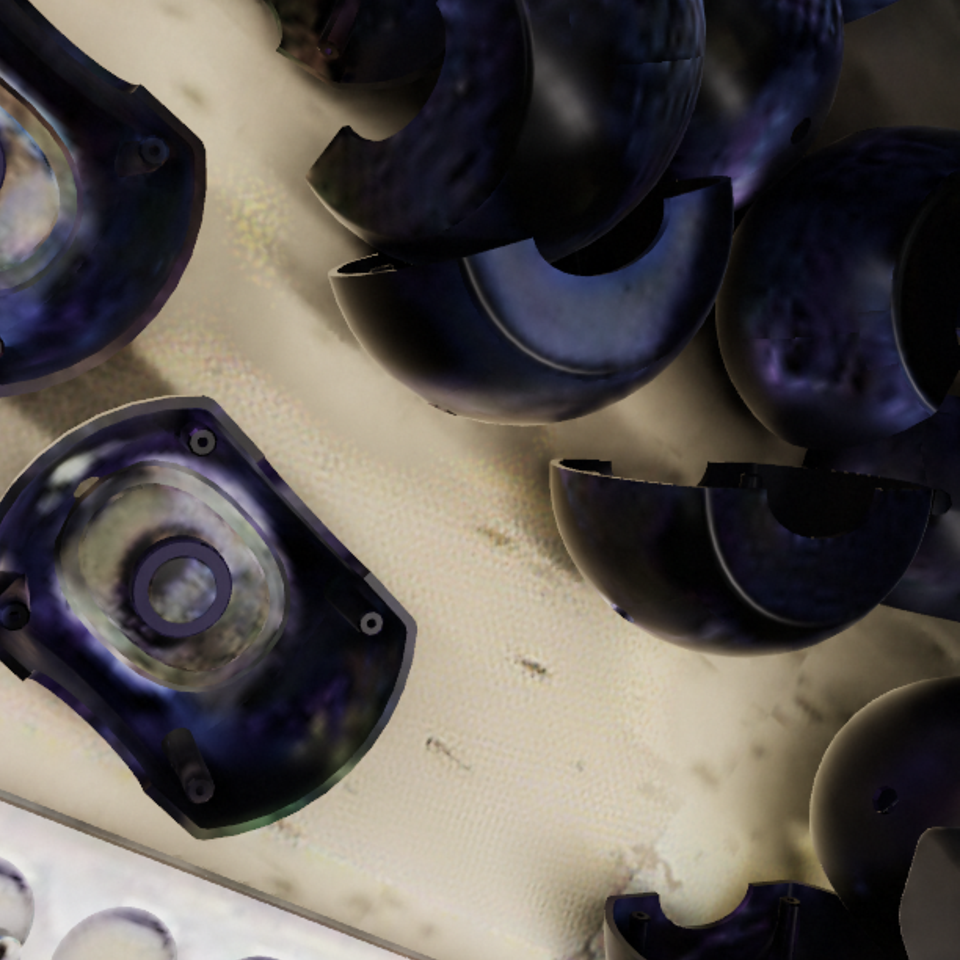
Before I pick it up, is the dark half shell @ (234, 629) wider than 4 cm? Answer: Yep
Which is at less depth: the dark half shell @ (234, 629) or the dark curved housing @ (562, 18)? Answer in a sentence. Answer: Weighing the dark half shell @ (234, 629) against the dark curved housing @ (562, 18) for camera distance, the nearer is the dark curved housing.
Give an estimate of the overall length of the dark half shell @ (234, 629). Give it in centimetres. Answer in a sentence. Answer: The length of the dark half shell @ (234, 629) is about 8.6 cm.
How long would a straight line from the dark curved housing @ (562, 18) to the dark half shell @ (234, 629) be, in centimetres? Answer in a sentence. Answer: The Euclidean distance from the dark curved housing @ (562, 18) to the dark half shell @ (234, 629) measures 13.5 cm.
